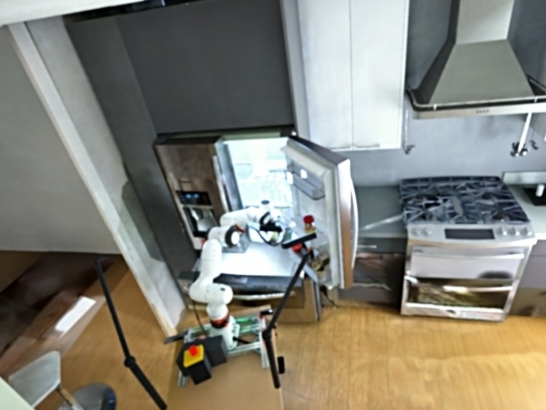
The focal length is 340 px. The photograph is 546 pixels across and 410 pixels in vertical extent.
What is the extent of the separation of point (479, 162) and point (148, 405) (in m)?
3.149

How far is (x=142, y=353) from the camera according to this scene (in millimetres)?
2977

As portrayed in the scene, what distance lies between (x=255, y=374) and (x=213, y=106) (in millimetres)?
1551

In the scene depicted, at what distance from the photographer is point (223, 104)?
6.636 feet

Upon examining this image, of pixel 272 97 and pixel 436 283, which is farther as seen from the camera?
pixel 436 283

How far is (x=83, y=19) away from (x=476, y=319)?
3.478 metres

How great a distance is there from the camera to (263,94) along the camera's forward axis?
1.939 metres

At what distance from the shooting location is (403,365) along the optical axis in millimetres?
2544

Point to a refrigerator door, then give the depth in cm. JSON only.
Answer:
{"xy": [310, 192], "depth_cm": 179.9}

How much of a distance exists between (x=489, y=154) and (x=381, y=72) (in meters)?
1.164

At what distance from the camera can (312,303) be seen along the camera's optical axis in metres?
2.777

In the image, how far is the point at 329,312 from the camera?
3.037 meters

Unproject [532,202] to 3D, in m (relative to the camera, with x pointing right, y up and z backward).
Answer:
(1.843, 0.021, -2.433)

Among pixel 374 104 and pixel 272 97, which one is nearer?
pixel 272 97

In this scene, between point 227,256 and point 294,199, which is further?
point 227,256

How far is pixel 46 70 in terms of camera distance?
72.65 inches

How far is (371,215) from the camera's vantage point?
263.4 cm

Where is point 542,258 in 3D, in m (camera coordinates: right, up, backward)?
(1.830, -0.363, -2.325)
